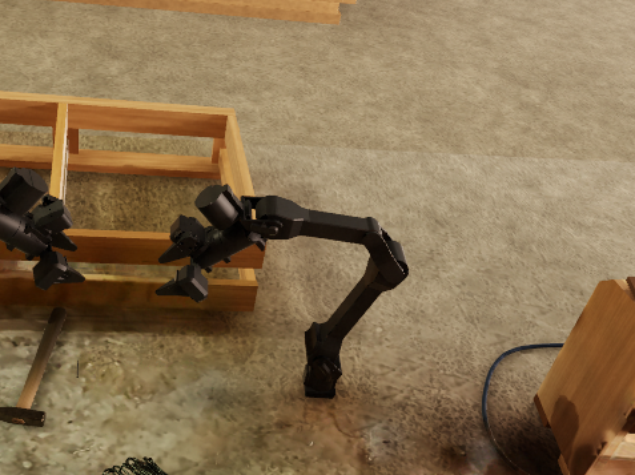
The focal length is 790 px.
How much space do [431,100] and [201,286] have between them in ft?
5.832

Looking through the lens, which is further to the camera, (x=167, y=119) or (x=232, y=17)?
(x=232, y=17)

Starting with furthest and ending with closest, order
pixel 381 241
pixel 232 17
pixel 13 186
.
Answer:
pixel 232 17 > pixel 381 241 > pixel 13 186

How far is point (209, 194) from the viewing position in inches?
53.59

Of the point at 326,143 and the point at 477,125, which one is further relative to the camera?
the point at 477,125

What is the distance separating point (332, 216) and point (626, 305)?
0.570 m

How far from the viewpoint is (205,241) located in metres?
1.401

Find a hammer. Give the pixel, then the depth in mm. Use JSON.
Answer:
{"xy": [23, 418], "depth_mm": 1459}

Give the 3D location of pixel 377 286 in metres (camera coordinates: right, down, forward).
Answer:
(0.112, 0.093, 1.496)

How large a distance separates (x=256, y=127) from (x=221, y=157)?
35.2 centimetres

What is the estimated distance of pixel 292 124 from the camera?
102.22 inches

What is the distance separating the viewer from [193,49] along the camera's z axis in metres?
2.905

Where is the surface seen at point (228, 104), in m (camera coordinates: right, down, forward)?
(-0.300, -0.446, 2.624)

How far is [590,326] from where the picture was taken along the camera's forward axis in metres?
1.598

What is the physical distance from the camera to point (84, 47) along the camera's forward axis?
2763mm

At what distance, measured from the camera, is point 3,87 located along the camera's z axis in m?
2.445

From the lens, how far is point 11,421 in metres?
1.464

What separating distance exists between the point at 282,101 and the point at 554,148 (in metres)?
0.961
